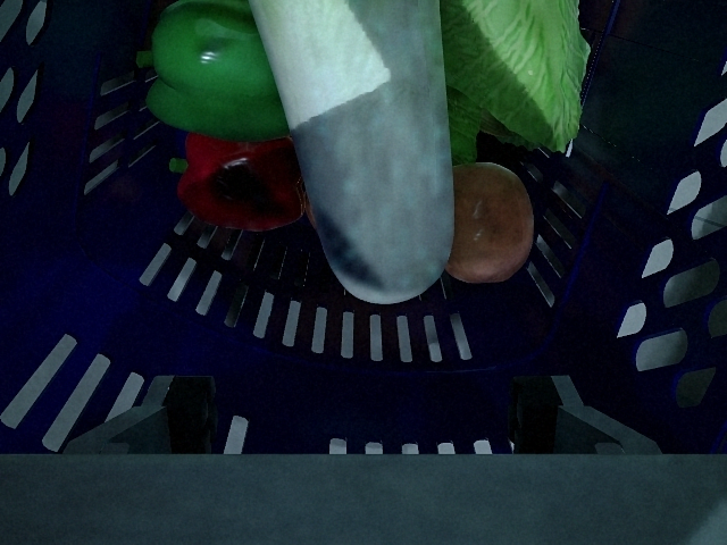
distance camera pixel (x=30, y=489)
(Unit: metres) 0.144 metres, roughly.
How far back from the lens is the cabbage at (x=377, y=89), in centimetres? Depth: 31.6 centimetres.
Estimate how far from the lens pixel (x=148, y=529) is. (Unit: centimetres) It's roughly 13.5 centimetres from the lens.
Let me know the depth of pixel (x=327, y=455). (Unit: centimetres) It's about 15.6 centimetres away.
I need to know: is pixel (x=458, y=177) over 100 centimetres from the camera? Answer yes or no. no
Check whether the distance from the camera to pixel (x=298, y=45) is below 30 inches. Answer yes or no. yes
